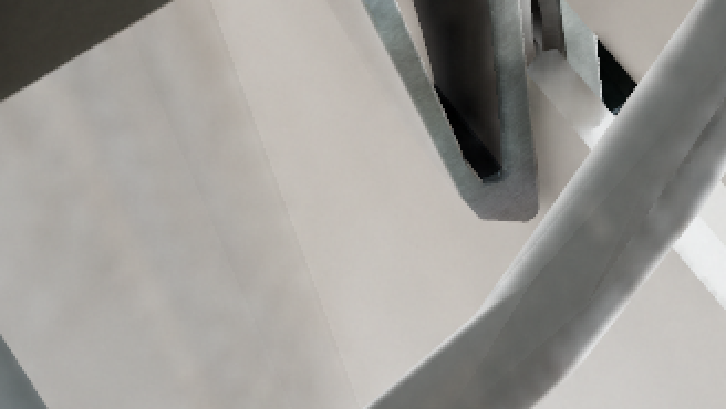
camera depth of pixel (257, 228) = 45.3 cm
distance from camera to pixel (423, 158) = 32.8 cm
estimated depth of pixel (627, 47) = 23.5 cm
range to pixel (510, 29) = 26.0 cm
range to pixel (408, 339) = 40.3 cm
